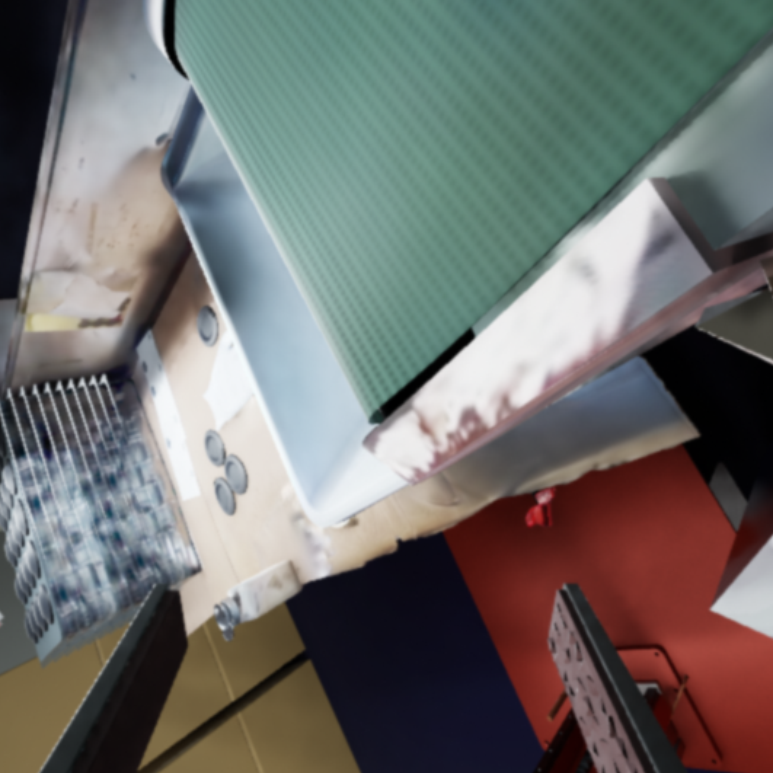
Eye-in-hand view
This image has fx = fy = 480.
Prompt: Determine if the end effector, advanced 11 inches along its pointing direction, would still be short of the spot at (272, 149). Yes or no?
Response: No

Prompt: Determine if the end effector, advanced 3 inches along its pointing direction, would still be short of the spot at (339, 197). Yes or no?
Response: Yes

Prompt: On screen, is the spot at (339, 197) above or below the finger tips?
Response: Above

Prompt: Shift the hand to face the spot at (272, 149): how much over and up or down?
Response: 2.2 inches left; 5.1 inches up

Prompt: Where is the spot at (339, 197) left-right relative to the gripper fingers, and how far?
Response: 0.6 inches left

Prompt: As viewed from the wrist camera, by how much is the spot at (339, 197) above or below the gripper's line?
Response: 4.1 inches up

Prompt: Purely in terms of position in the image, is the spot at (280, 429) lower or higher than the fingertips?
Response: Higher

